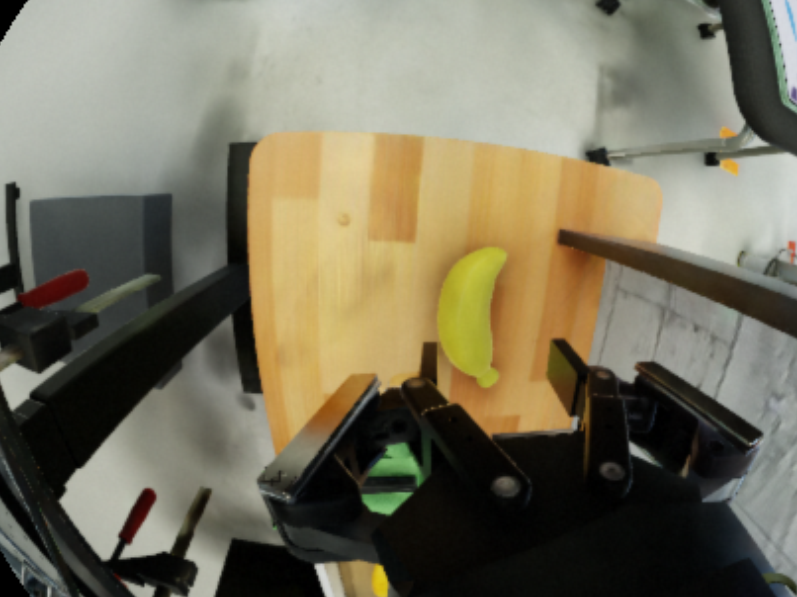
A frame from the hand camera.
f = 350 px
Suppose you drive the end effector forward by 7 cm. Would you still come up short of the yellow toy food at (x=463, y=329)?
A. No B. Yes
A
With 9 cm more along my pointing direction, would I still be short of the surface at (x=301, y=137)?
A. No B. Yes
A
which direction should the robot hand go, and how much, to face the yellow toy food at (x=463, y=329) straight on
1.3 cm left, then 0.1 cm up.
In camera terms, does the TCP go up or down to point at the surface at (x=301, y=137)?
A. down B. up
B
